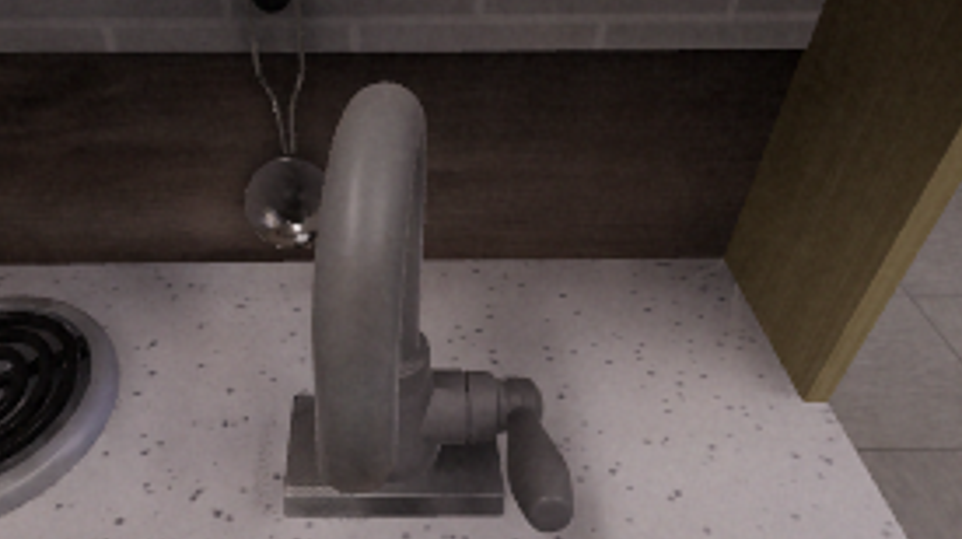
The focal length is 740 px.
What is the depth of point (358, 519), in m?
0.306
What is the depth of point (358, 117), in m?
0.171
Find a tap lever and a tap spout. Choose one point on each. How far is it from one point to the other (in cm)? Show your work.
Tap lever: pixel (540, 495), depth ≈ 24.5 cm
Tap spout: pixel (376, 250), depth ≈ 15.6 cm
Gap across the image ≈ 9.9 cm
Depth gap = 24.5 - 15.6 = 8.9 cm
Straight-line distance = sqrt(gap across the image^2 + depth gap^2) = sqrt(9.9^2 + 8.9^2) = 13.3 cm
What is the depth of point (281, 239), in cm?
39.0
